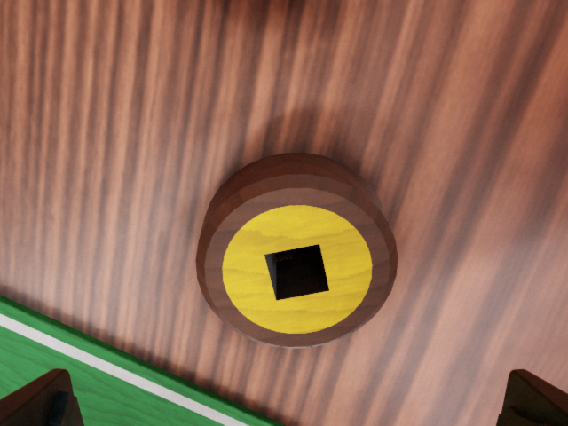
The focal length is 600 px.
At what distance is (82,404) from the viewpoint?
0.191m

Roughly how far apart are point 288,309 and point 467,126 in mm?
67

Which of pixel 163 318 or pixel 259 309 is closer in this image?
pixel 259 309

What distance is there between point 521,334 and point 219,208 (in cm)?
10.6

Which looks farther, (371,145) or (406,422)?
(406,422)

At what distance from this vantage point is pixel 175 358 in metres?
0.189

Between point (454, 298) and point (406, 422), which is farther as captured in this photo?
point (406, 422)

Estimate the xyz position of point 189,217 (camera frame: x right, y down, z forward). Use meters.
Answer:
(-0.026, 0.001, 0.167)

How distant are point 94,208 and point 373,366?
99 millimetres

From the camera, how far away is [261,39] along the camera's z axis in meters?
0.146

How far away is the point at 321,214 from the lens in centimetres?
14.4

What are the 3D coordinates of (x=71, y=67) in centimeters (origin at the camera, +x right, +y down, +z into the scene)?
(-5.3, -3.6, 14.9)

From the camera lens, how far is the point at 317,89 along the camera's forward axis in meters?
0.152

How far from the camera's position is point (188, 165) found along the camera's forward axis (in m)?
0.160

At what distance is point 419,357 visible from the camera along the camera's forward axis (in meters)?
0.190

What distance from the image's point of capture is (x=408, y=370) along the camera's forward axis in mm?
192

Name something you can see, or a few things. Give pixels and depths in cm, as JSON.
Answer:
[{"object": "caster", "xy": [327, 199], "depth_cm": 14.3}]

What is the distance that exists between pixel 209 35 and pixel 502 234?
0.098 metres
